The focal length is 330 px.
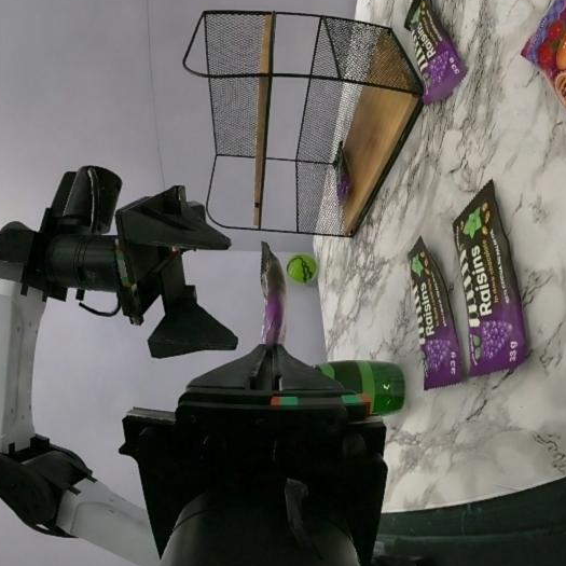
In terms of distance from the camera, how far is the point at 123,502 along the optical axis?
248 millimetres

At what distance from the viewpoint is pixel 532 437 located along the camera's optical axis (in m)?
0.141

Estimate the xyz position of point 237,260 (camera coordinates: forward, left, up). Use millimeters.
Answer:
(938, 131, 65)

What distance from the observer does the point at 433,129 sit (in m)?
0.266

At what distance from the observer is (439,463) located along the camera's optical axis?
238 millimetres

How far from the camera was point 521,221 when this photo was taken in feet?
0.545

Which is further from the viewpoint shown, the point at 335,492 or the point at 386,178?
the point at 386,178

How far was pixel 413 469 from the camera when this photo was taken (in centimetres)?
28.1

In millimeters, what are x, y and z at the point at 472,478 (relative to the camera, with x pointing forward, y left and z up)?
(188, -143, -151)

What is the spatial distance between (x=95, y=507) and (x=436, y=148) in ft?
1.532

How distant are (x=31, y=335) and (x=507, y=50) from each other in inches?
19.38

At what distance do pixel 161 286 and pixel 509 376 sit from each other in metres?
0.294

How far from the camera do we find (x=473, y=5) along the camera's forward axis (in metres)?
0.163

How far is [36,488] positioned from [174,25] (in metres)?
0.748

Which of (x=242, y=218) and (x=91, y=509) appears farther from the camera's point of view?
(x=242, y=218)

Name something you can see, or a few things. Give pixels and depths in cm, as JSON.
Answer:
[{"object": "shelf", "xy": [375, 148], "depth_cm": 38.1}, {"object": "purple snack packet", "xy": [435, 306], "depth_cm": 26.0}]

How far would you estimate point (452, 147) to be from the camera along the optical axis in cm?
23.9
